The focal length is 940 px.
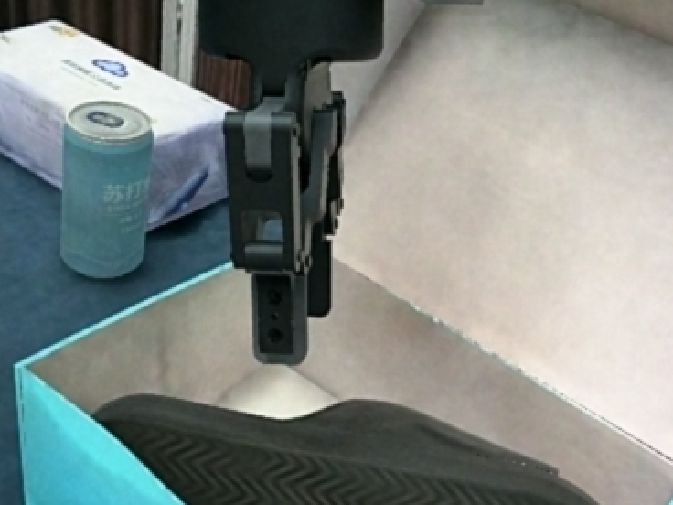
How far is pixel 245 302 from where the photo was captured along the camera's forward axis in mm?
585

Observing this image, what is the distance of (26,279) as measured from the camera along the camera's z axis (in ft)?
2.236

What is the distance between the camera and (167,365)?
54.9cm

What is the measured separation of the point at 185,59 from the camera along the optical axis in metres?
1.269

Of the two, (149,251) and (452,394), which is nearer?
(452,394)

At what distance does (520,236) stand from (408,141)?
3.72 inches

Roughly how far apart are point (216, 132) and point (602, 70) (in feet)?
1.072

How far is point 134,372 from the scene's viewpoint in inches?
20.82

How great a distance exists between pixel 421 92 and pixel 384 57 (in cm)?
3.3

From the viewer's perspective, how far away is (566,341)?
51.3cm

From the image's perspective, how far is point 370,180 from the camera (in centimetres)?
58.6

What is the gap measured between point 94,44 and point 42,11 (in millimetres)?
477

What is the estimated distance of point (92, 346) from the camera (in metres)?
0.496

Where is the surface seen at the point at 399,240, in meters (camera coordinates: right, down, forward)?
(0.038, -0.007, 0.568)

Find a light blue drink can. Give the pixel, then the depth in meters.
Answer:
[110,244], 0.672 meters

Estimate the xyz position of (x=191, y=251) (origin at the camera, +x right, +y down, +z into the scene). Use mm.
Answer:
(-111, 0, 741)
